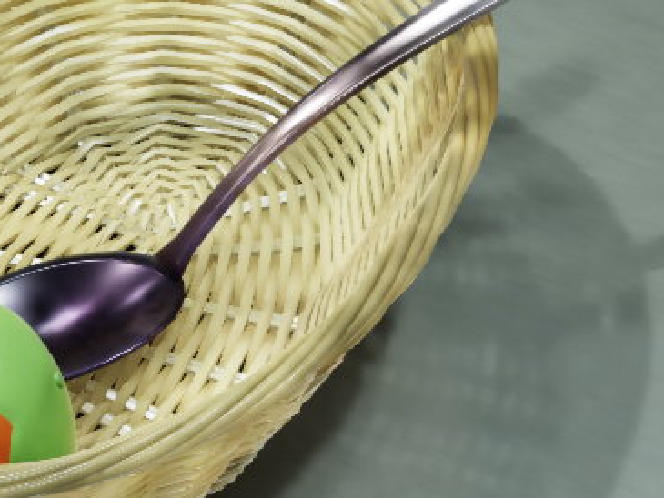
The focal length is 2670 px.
(1) What's the distance from my viewpoint to point <99, 11>?
Solution: 64.0 cm.
(2) Find the distance between point <370, 300> and point <99, 11>.
Solution: 17.1 cm.
(3) Can you estimate how far point <586, 468> is from point <20, 84>?
Solution: 17.1 cm.
(4) Is point <381, 378> less than 44 cm from the camera? (yes/no)
Solution: No.
(5) Is point <493, 360> at a shallower depth than point <370, 300>? (yes/no)
Solution: No.
(6) Estimate the distance between the camera and point <586, 468>.
Solution: 54.8 cm.
